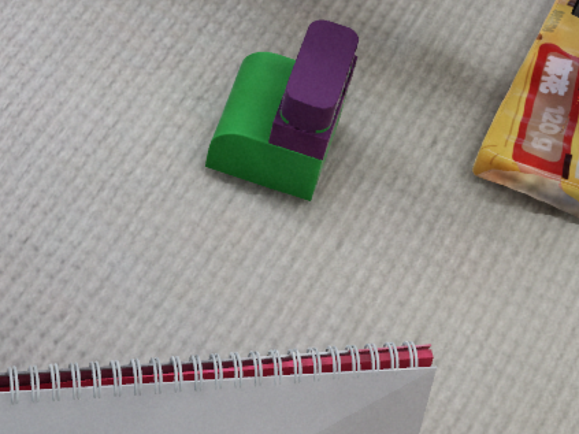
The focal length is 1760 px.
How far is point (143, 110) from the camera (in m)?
1.006
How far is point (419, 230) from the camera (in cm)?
98.8
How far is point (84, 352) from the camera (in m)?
0.924
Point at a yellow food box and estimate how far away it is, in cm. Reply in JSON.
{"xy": [567, 159], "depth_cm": 99.6}
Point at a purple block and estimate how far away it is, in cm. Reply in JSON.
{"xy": [311, 88], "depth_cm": 92.9}
